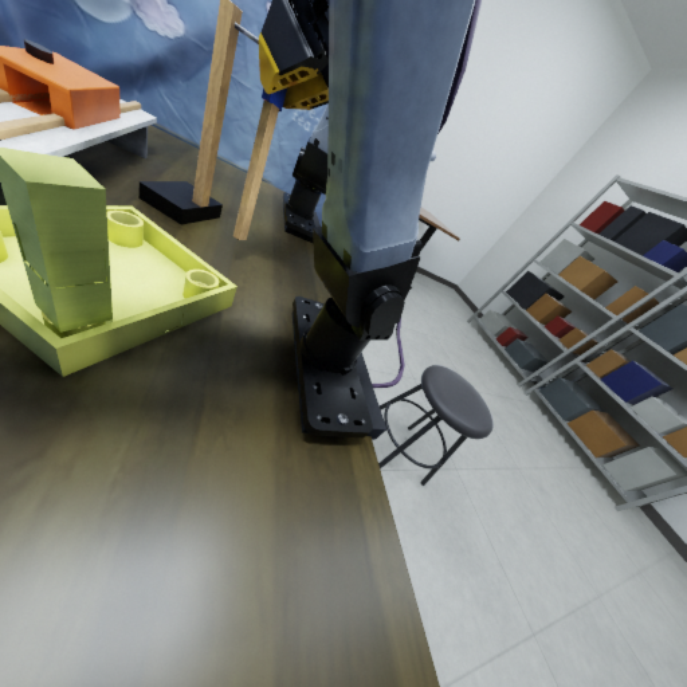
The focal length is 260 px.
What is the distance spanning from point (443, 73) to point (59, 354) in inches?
10.74

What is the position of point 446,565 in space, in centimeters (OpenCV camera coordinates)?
(39.4, 85.2, 99.2)

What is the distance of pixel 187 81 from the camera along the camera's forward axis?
1.868ft

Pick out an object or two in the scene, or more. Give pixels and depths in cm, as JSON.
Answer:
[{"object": "post", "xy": [157, 193], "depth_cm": 36.8}, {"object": "stool", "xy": [444, 388], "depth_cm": 97.2}]

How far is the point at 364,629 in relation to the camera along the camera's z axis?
16.8cm

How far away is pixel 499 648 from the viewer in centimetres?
88.3

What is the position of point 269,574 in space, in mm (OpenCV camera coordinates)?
(-47, 147, 164)

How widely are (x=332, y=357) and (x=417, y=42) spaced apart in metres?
0.217

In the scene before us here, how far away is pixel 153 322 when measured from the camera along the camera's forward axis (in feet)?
0.734

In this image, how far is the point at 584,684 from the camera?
0.934 m

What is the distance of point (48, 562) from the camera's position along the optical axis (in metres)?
0.128

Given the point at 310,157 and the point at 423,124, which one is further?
the point at 310,157

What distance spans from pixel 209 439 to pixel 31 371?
12.6 centimetres

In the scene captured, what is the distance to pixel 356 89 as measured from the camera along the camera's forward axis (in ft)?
0.385

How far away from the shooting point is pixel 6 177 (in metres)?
0.126

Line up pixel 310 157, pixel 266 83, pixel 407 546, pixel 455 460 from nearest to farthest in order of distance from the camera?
pixel 266 83 < pixel 310 157 < pixel 407 546 < pixel 455 460

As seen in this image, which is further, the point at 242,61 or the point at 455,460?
the point at 455,460

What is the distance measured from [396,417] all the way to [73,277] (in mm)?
1426
